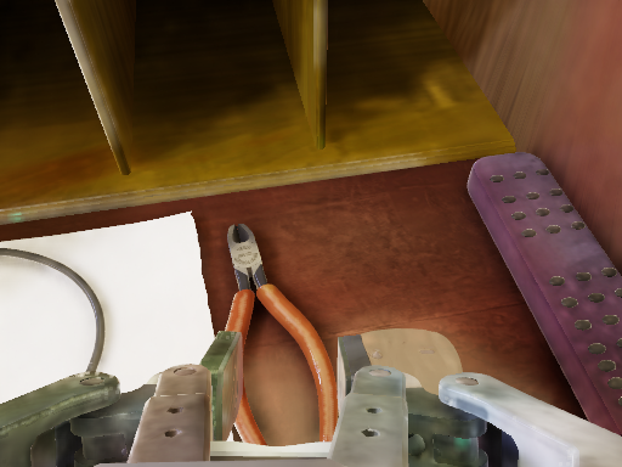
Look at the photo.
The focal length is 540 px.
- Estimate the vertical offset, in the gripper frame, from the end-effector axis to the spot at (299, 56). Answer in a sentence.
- In the gripper's frame, the vertical correction needed to align with the spot at (299, 56) is 13.8 centimeters up.
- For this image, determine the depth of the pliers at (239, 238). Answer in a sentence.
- The distance from the camera to the pliers at (239, 238) is 29.3 centimeters.
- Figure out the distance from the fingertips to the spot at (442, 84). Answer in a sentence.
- From the end effector fingertips to the spot at (442, 84) it is 27.5 centimeters.
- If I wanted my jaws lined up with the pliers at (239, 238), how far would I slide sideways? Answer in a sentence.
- Relative to the jaws, the side-to-side position of the pliers at (239, 238) is 3.2 centimeters to the left.
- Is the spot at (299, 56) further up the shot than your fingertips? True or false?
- True.
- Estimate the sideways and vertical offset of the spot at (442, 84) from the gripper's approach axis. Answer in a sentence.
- To line the gripper up with the spot at (442, 84) in its own frame, it should move 10.0 centimeters to the right and 12.6 centimeters up.
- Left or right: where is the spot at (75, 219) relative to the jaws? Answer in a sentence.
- Relative to the gripper, the spot at (75, 219) is on the left.
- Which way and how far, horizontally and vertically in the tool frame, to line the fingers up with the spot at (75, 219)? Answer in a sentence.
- To center the spot at (75, 219) on the tool axis, the gripper moves 12.8 centimeters to the left and 3.6 centimeters up.
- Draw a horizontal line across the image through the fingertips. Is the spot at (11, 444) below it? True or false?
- True.
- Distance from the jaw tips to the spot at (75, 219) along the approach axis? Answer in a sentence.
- Along the tool axis, the spot at (75, 219) sits beyond the tool tip by 14.2 centimeters.
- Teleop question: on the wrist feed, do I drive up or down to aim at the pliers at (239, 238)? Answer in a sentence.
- For the jaws to point directly at the pliers at (239, 238), the camera frame direction is up.
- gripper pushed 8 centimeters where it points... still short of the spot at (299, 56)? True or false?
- true
